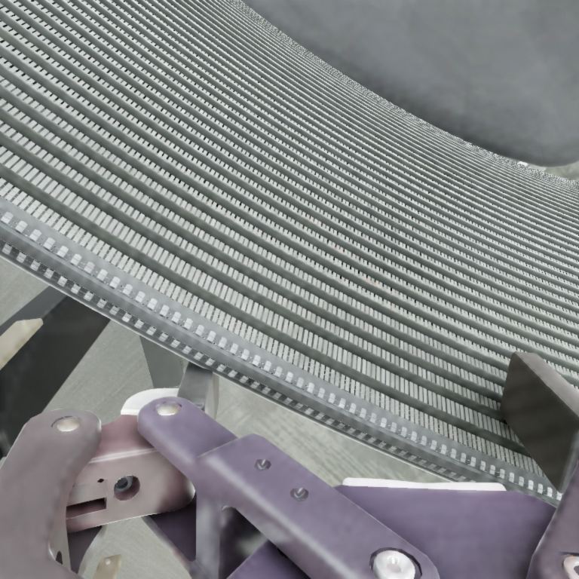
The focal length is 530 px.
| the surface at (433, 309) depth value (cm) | 18.4 |
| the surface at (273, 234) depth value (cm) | 16.5 |
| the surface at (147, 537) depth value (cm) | 131.4 |
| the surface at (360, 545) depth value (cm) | 7.2 |
